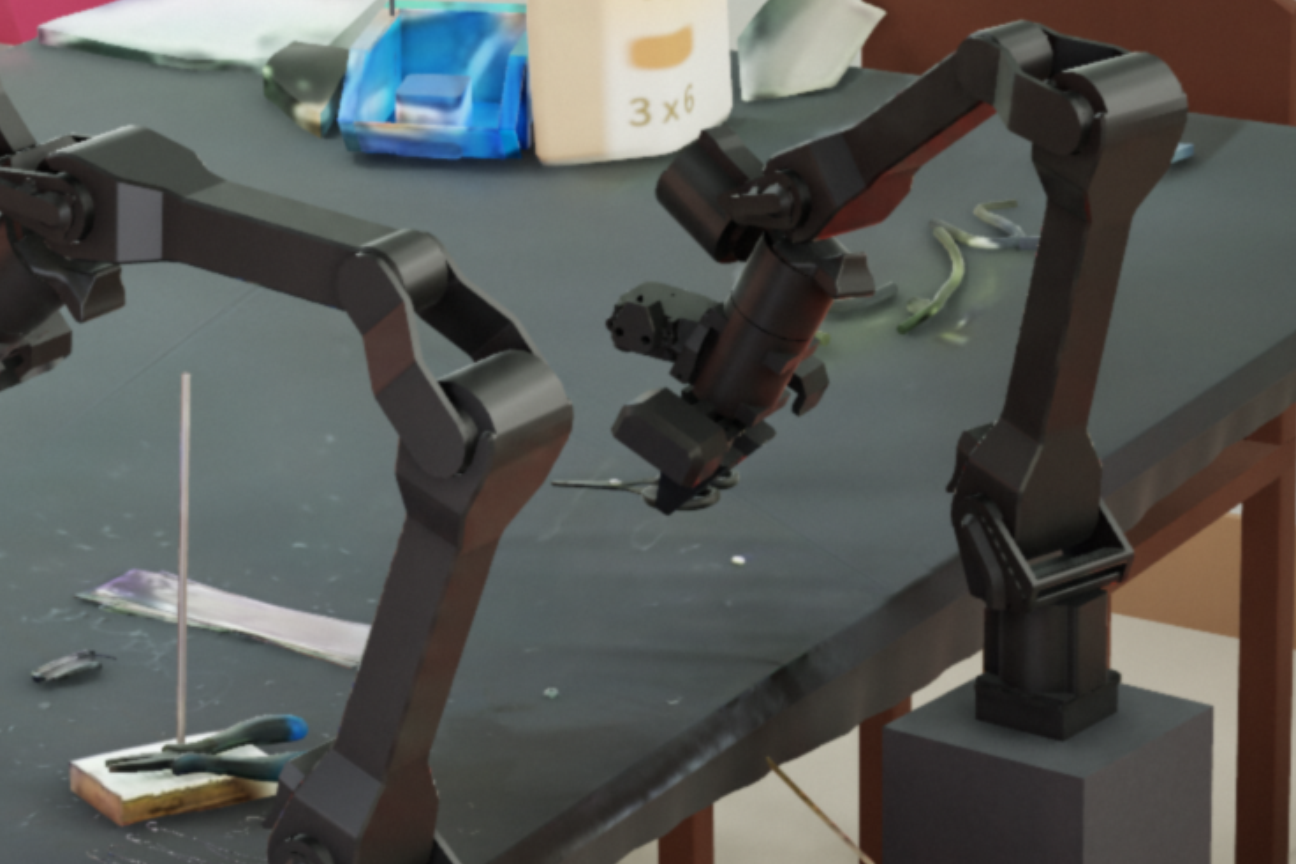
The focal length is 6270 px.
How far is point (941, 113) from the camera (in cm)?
361.3
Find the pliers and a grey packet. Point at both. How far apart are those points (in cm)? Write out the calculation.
Pliers: pixel (199, 762), depth ≈ 356.8 cm
Grey packet: pixel (805, 57), depth ≈ 497.8 cm
Offset across the image ≈ 64.1 cm
Depth offset = 497.8 - 356.8 = 141.0 cm
Distance = sqrt(offset across the image^2 + depth offset^2) = sqrt(64.1^2 + 141.0^2) = 154.9 cm
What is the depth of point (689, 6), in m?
4.790
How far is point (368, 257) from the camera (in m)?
3.055
